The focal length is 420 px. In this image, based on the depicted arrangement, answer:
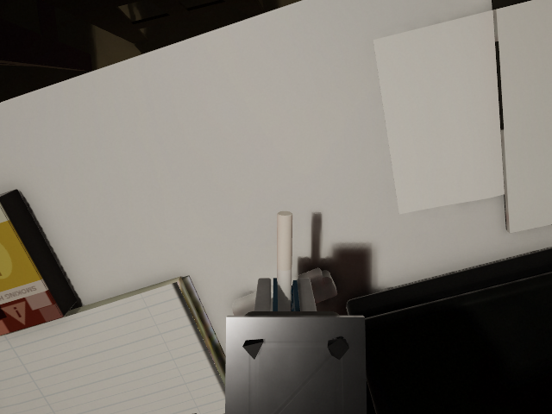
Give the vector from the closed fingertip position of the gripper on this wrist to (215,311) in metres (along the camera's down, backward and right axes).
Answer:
(0.037, -0.118, -0.050)

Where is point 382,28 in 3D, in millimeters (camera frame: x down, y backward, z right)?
(-108, -253, 65)

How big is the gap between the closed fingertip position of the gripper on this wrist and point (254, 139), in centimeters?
11.7

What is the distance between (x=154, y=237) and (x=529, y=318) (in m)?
0.257

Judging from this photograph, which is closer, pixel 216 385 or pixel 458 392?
pixel 458 392

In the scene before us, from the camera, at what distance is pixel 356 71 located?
261 millimetres

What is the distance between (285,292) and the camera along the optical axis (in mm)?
191

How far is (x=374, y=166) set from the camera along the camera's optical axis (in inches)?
11.02

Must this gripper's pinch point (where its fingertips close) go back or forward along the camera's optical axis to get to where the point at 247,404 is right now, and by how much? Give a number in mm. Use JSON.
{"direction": "back", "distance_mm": 119}

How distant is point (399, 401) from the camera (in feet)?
0.957

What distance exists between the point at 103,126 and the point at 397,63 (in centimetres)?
19.1

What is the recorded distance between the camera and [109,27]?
2.535 feet

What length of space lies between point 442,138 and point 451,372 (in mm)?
158

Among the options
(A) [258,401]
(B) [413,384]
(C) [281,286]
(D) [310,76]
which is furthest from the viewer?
(B) [413,384]

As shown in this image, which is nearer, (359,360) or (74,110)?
(359,360)

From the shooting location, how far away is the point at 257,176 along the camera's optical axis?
0.282m

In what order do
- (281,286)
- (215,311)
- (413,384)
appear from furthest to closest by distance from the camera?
(215,311), (413,384), (281,286)

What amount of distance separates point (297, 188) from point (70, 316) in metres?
0.190

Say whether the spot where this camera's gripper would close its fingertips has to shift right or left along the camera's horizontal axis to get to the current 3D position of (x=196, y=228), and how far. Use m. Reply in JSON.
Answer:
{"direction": "left", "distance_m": 0.060}

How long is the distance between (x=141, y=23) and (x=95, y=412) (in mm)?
708

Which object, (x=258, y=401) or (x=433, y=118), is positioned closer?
(x=258, y=401)

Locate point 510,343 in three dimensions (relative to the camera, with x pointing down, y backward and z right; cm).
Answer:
(9.1, -27.6, 15.5)

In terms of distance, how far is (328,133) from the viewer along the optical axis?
273mm

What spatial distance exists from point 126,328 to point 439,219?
0.239m

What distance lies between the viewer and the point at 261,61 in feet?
0.849

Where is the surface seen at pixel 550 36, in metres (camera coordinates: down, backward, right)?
(-0.102, -0.249, 0.164)

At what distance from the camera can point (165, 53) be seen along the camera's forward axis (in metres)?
0.257
